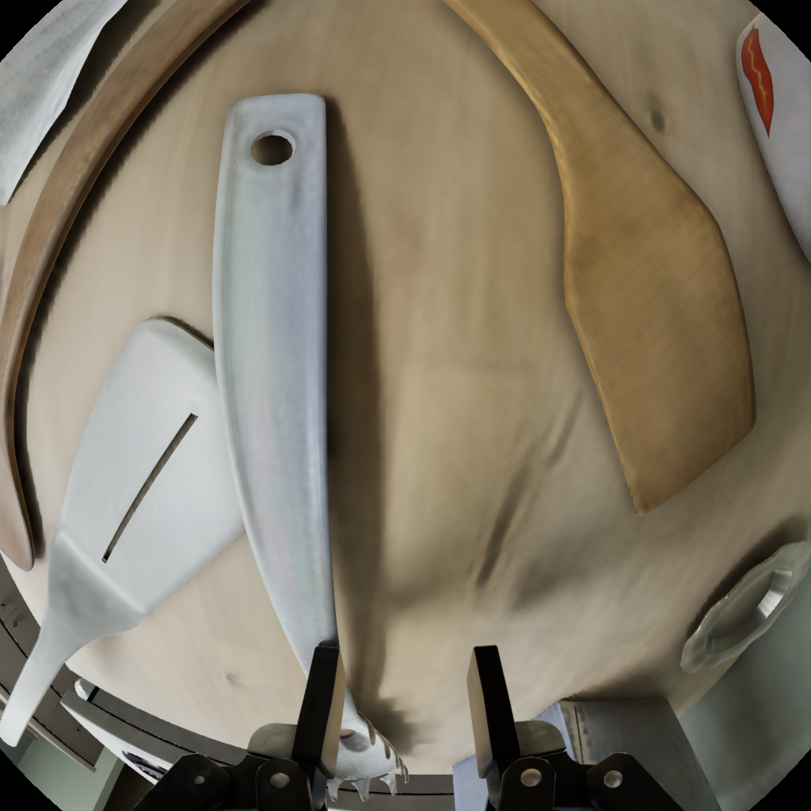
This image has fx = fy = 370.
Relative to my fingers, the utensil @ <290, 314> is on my left.
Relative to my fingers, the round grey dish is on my right.
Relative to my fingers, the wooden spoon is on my left.
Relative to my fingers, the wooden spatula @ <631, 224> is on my right.
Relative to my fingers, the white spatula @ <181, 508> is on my left.
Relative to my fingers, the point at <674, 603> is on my right.
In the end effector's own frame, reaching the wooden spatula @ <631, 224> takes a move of 54 mm right, 124 mm up and 13 mm forward.
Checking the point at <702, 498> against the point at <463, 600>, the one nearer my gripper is the point at <463, 600>.
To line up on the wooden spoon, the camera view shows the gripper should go up.
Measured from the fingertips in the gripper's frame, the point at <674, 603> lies 120 mm right, 16 mm down and 19 mm forward.
